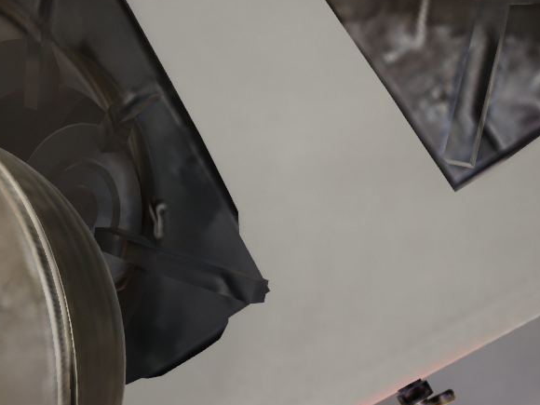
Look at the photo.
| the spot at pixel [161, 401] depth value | 407 mm |
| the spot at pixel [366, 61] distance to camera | 359 mm |
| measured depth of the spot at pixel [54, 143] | 531 mm |
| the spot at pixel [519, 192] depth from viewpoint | 325 mm |
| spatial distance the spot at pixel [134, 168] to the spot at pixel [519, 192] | 279 mm |
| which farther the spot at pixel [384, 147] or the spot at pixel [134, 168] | The spot at pixel [134, 168] |
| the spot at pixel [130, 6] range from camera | 427 mm |
